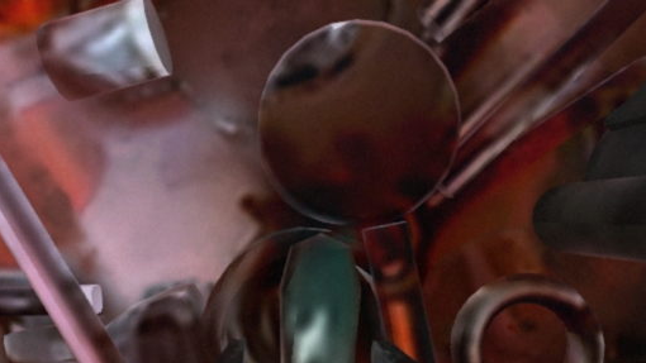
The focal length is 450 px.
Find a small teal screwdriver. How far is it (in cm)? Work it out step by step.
Location: (333, 301)
Edge pixels: (281, 344), (355, 344)
Size in the image = 355 - 281 = 74 px
Actual size ≈ 1.3 cm
Distance = focal length · actual size / size in the image = 450 · 1.3 / 74 = 7.9 cm
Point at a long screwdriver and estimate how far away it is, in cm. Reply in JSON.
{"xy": [12, 221], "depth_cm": 8.1}
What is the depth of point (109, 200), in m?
0.118
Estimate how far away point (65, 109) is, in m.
0.117
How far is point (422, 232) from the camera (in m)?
0.119
